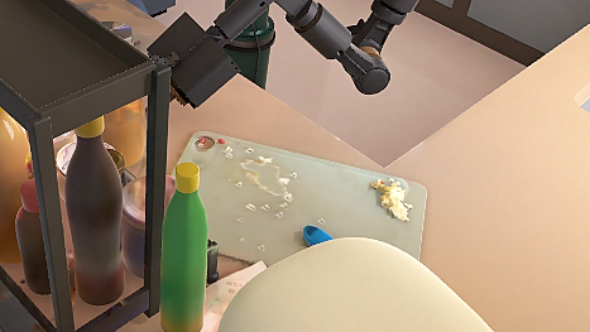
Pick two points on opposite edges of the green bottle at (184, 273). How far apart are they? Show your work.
Actual size ≈ 4.8 cm
Endpoints: (160, 272), (207, 274)
Size in the image = √((207 − 160)² + (274 − 272)²) = 47 px
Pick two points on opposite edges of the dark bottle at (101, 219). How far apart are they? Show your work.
Actual size ≈ 5.6 cm
Endpoints: (68, 220), (122, 219)
Size in the image = √((122 − 68)² + (220 − 219)²) = 54 px
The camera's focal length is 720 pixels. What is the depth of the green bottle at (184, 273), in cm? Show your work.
Depth = focal length × actual size ÷ size in the image = 720 × 4.8 ÷ 47 = 73.5 cm
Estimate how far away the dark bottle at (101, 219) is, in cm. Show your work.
Depth = focal length × actual size ÷ size in the image = 720 × 5.6 ÷ 54 = 74.7 cm
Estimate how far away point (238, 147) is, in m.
1.104
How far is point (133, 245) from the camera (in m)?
0.835
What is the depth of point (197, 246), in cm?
70.1
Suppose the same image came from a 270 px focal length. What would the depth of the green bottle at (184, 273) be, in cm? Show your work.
Depth = focal length × actual size ÷ size in the image = 270 × 4.8 ÷ 47 = 27.6 cm
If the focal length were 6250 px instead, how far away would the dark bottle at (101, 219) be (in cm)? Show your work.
Depth = focal length × actual size ÷ size in the image = 6250 × 5.6 ÷ 54 = 648.1 cm
